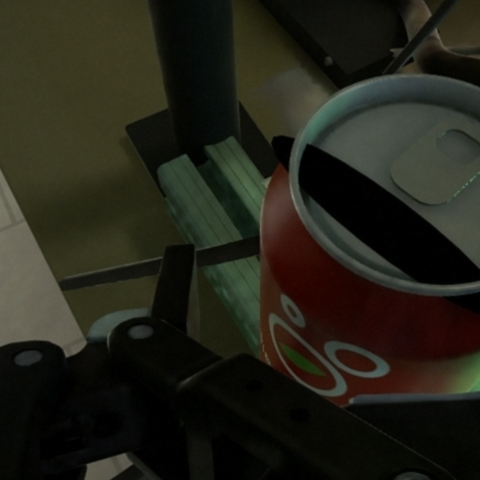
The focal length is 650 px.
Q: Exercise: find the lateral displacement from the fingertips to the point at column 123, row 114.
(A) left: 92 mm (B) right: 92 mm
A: (A) left: 92 mm
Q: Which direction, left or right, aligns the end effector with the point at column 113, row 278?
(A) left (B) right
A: (A) left
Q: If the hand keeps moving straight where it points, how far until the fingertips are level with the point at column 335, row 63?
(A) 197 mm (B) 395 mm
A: (A) 197 mm
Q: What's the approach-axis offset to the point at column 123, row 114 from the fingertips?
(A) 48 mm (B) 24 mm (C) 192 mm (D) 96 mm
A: (C) 192 mm
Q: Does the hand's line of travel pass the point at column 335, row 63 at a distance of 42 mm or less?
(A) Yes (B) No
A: (A) Yes
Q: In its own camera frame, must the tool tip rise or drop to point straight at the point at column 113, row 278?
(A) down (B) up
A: (A) down
